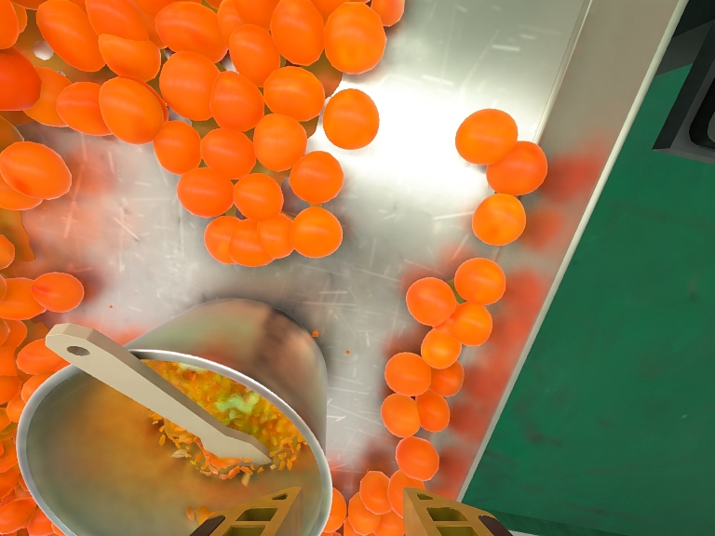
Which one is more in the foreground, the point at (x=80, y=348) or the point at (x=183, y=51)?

Pretty sure it's the point at (x=80, y=348).

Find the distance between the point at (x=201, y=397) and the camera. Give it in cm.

Looks like 20.5 centimeters.

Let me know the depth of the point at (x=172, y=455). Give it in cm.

Estimated at 21.8 centimeters.

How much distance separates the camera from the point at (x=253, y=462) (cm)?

About 22.5 centimeters from the camera.

